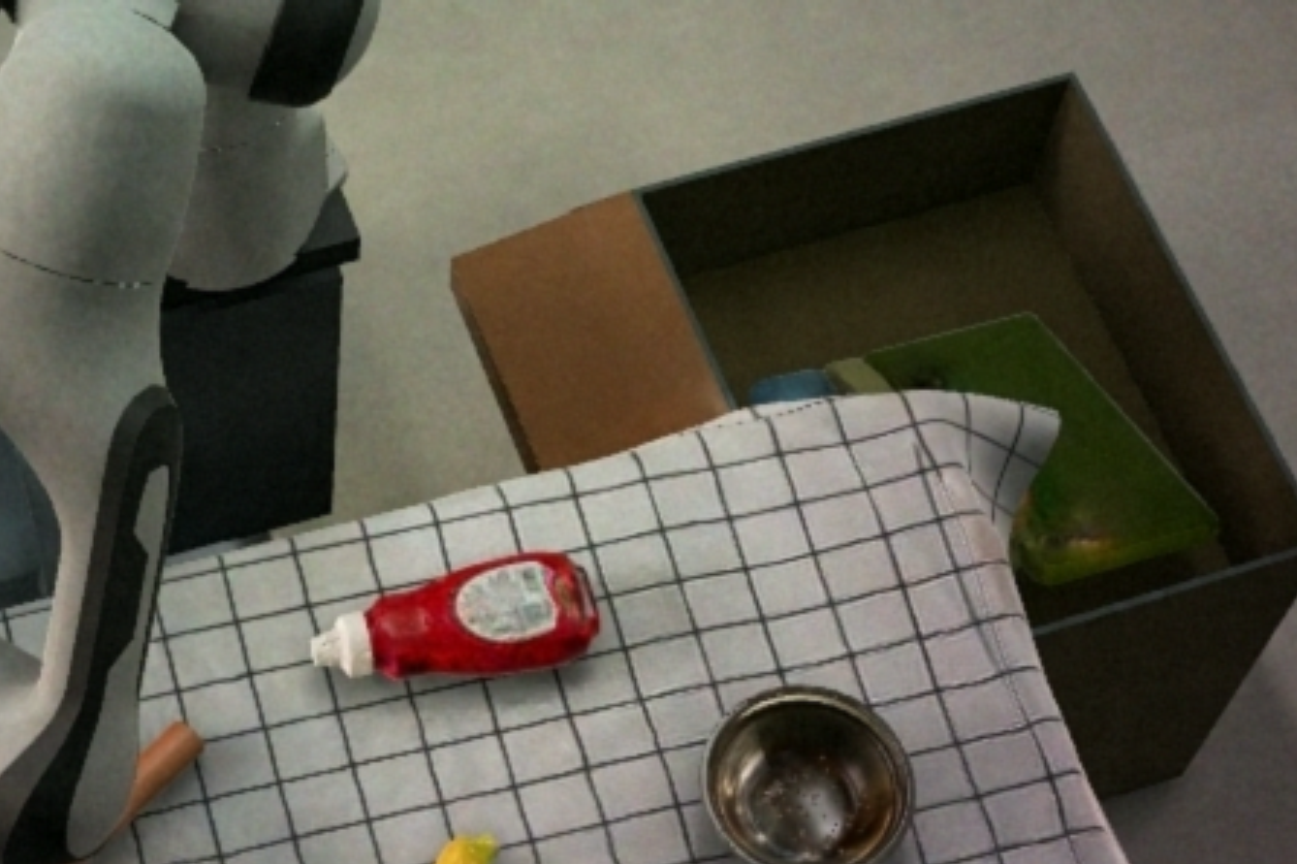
[request] Set the gripper width for the red bottle at (513, 609): how wide is it?
[reply] 0.07 metres
[request] Measure longest side of the red bottle at (513, 609).
[reply] 0.15 metres
[request] camera to the metal bowl distance pls
[reply] 1.96 metres
[request] how far away is the red bottle at (513, 609) from the camera in this shot
[reply] 1.96 metres
